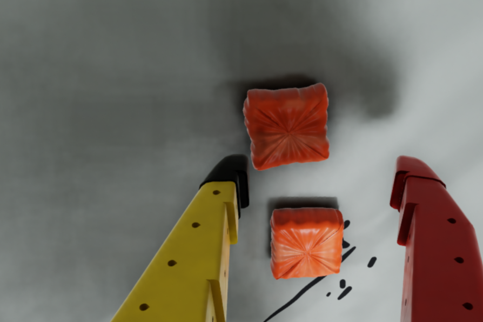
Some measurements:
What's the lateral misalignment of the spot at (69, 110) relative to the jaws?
left 5.9 cm
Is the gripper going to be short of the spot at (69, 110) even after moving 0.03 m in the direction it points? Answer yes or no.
no
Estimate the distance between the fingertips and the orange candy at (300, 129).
0.8 cm
